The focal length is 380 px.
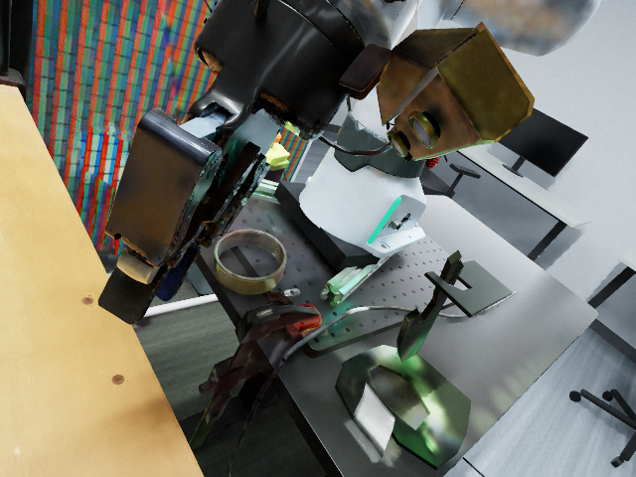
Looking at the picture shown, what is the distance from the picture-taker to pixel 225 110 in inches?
6.43

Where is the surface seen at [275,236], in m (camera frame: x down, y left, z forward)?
(-0.003, 0.059, 0.537)

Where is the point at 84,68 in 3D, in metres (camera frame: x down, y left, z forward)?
(-0.410, 0.560, 0.923)

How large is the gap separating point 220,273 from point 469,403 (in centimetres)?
32.5

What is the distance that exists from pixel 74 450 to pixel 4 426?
42 millimetres

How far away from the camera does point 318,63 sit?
0.16m

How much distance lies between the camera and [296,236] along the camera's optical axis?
0.56m

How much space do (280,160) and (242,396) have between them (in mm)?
807

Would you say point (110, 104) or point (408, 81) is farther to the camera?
point (110, 104)

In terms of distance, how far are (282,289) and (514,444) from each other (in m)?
1.75

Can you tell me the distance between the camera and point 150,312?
1.36 meters

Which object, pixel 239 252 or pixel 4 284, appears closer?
pixel 4 284

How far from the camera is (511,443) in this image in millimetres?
1687

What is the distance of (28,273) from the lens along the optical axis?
12.50 inches

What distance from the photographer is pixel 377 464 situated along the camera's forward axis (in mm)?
337

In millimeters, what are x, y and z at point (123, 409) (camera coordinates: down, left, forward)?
(119, 135, 266)

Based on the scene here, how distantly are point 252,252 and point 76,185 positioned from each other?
0.88 m

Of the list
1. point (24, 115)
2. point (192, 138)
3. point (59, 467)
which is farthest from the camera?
point (24, 115)

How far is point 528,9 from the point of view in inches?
14.81

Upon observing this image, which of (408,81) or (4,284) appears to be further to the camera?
(4,284)

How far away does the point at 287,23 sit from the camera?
5.98 inches

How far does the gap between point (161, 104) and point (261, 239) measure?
32.22 inches

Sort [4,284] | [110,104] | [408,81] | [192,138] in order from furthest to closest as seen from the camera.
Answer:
[110,104]
[4,284]
[408,81]
[192,138]
